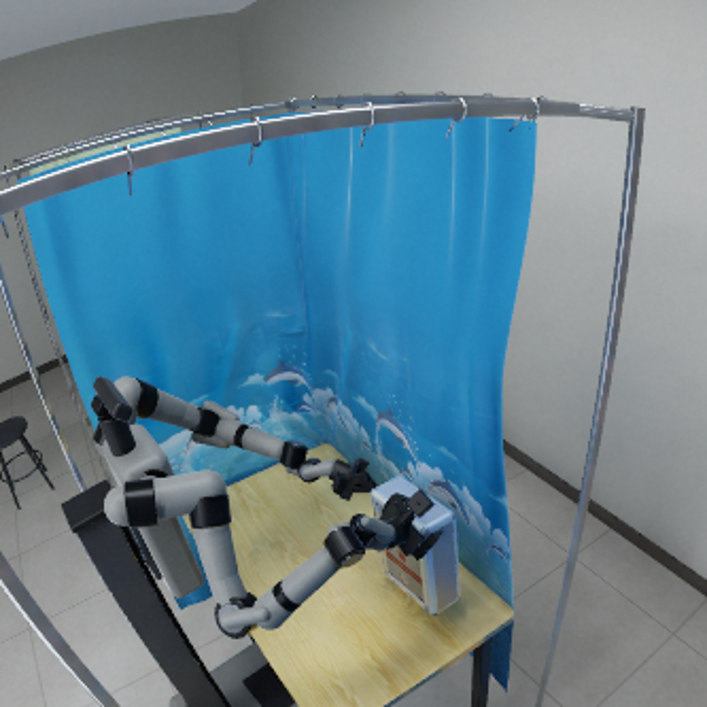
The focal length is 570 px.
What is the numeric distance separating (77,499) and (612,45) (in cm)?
218.4

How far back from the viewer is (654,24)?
1.557 m

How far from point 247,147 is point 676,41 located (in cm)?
141.2

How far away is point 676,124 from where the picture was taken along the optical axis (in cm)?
162.6

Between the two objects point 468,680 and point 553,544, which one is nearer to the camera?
point 468,680

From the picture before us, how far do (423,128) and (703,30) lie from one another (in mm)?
1208

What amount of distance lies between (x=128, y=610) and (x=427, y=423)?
0.871 metres

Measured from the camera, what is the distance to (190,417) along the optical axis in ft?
4.759

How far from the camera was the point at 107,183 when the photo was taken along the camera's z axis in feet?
4.537

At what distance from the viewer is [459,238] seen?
103.5 cm

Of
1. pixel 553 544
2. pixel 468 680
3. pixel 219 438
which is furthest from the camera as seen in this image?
pixel 553 544

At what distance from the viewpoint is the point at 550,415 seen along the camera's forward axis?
2637 mm

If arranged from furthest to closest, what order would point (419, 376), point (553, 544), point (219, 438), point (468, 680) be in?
point (553, 544) > point (468, 680) > point (219, 438) > point (419, 376)

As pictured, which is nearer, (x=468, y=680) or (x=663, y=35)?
(x=663, y=35)

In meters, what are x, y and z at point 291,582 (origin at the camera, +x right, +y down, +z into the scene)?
(-0.127, 0.427, 1.014)

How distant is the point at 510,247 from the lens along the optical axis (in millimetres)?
928

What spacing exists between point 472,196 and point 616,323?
0.343 m

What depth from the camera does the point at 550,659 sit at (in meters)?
1.310

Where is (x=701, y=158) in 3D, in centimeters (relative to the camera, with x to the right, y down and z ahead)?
(110.7, -71.3, 158.1)

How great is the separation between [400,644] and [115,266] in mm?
1243

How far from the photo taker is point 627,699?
1.628 m

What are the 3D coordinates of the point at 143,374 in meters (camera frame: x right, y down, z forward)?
(-0.624, 0.043, 1.618)
